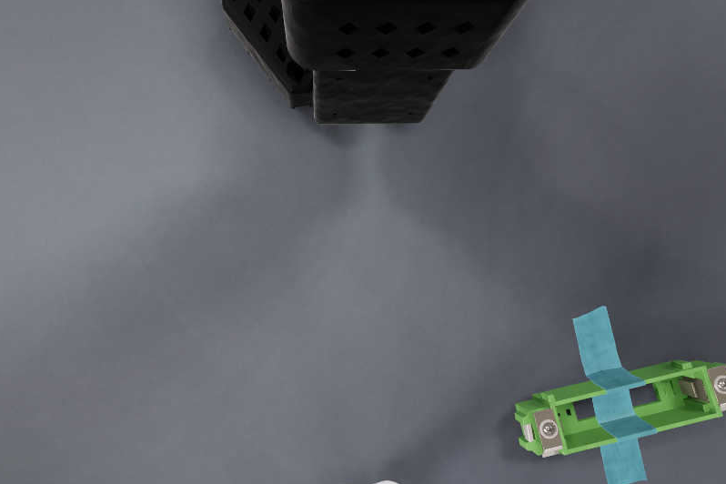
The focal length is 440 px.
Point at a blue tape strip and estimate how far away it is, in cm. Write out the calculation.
Location: (613, 420)
Edge pixels: (600, 306), (637, 481)
Span in pixels = sqrt((637 - 600)^2 + (481 - 306)^2) = 179 px
Physical span: about 7.0 cm
Depth = focal length * physical span / span in pixels = 440 * 7.0 / 179 = 17.2 cm
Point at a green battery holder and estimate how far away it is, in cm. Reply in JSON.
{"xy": [675, 408], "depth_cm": 18.0}
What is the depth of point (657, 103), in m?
0.201
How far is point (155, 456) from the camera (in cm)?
17.9
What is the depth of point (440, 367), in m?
0.184
